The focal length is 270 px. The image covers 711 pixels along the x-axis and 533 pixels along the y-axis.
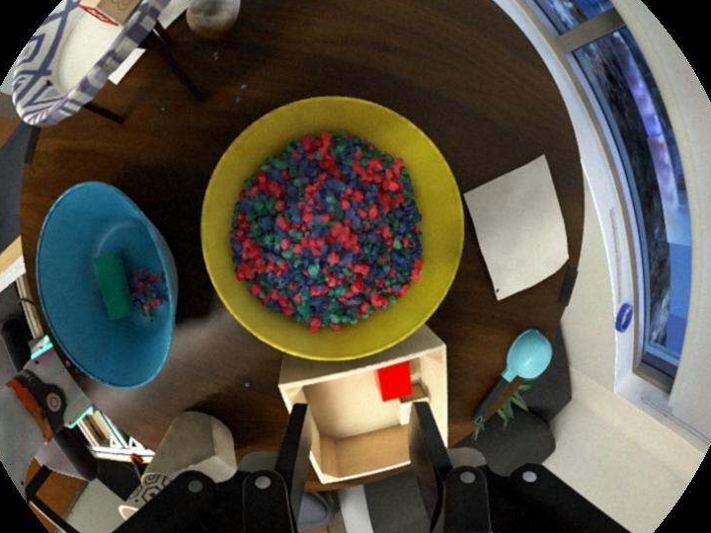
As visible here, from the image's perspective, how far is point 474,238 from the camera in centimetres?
25.5

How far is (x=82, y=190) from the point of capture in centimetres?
13.4

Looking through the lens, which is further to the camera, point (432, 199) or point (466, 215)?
point (466, 215)

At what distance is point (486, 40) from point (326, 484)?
59.4 cm

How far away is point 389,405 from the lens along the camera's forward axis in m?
0.269

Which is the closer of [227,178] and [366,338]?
[227,178]

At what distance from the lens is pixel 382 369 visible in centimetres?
22.7

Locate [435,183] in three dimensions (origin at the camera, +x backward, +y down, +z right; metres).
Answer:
(-0.184, -0.060, 0.057)

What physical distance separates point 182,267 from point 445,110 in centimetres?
29.1

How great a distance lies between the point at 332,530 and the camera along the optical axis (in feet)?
3.691

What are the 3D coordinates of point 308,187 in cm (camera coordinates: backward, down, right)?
(-18.5, -5.6, -3.3)

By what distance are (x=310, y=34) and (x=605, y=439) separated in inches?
67.71

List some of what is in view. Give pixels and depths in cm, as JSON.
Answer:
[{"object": "blue bowl", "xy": [125, 351], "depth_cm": 19.1}, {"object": "white napkin", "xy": [522, 257], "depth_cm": 26.2}, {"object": "yellow bowl", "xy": [321, 117], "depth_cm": 16.7}]

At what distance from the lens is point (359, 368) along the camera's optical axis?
0.627 feet

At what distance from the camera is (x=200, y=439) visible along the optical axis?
0.662ft

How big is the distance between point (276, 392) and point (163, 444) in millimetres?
136

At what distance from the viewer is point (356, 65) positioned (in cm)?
20.9

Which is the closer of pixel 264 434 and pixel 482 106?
pixel 482 106
